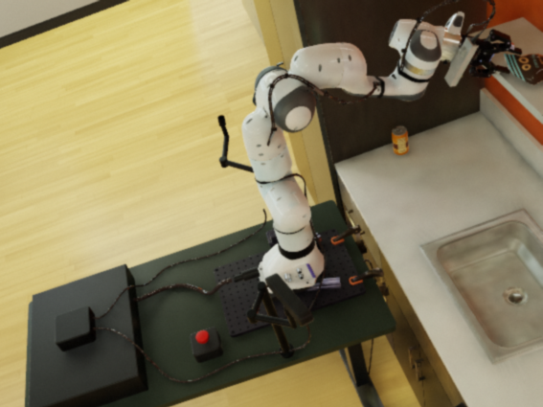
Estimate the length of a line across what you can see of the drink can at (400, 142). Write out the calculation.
Real size ≈ 10.9 cm
Endpoints: (399, 126), (401, 154)
Size in the image = √((401 − 399)² + (154 − 126)²) = 28 px
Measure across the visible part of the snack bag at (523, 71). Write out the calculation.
Real size ≈ 7.0 cm
Endpoints: (523, 55), (523, 80)
Size in the image = 80 − 55 = 25 px
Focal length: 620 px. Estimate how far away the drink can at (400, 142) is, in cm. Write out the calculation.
Distance = focal length × real size / size in the image = 620 × 10.9 / 28 = 241.4 cm
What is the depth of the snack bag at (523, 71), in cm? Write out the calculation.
Distance = focal length × real size / size in the image = 620 × 7.0 / 25 = 173.6 cm
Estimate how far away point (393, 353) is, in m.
2.791
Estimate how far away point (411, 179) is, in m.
2.285
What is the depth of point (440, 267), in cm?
199.6
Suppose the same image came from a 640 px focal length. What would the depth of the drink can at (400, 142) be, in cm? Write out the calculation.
Distance = focal length × real size / size in the image = 640 × 10.9 / 28 = 249.1 cm
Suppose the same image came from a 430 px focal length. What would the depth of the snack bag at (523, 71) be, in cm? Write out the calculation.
Distance = focal length × real size / size in the image = 430 × 7.0 / 25 = 120.4 cm
